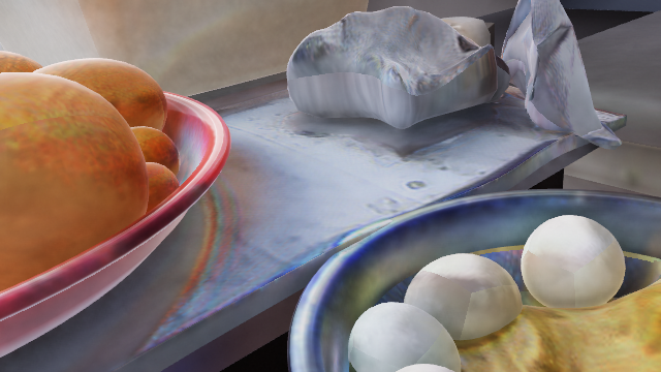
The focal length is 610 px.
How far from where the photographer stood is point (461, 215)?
1.061 feet

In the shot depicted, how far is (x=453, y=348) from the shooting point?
0.789 ft

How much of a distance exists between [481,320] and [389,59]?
20.6 cm

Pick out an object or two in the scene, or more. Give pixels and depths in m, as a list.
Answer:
- peeled egg [462, 304]: 0.262 m
- grey rag [371, 80]: 0.415 m
- red rimmed round container [70, 280]: 0.202 m

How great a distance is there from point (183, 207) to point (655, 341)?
0.656ft

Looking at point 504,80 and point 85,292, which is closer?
point 85,292

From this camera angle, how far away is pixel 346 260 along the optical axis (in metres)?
0.28

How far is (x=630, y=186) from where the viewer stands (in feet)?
6.90

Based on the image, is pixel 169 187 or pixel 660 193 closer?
pixel 169 187

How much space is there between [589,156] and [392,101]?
1991 mm

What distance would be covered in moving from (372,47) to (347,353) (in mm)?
229

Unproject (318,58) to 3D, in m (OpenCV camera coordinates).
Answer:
(-0.008, -0.090, 0.435)

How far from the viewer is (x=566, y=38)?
0.43 metres

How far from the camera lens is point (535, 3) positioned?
1.394 ft

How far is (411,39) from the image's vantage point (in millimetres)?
437

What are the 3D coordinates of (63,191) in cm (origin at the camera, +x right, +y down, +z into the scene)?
(-9.3, 0.2, 21.4)

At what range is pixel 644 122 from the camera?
7.251 ft

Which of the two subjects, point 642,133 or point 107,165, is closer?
point 107,165
